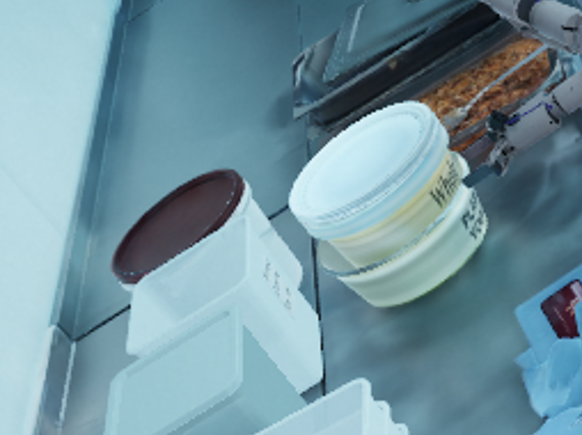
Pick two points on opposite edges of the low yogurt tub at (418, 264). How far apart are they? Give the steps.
Physical size ≈ 26.1 cm
Opposite edges: (341, 281), (485, 223)
Size in pixels = √((485 − 341)² + (281 − 223)²) = 155 px
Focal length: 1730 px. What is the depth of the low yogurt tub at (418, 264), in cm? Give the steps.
Depth = focal length × physical size ÷ size in pixels = 1730 × 26.1 ÷ 155 = 291.3 cm
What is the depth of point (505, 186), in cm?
302.2
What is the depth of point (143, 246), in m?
3.144
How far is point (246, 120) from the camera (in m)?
3.985
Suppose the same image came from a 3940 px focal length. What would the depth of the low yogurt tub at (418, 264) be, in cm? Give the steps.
Depth = focal length × physical size ÷ size in pixels = 3940 × 26.1 ÷ 155 = 663.4 cm
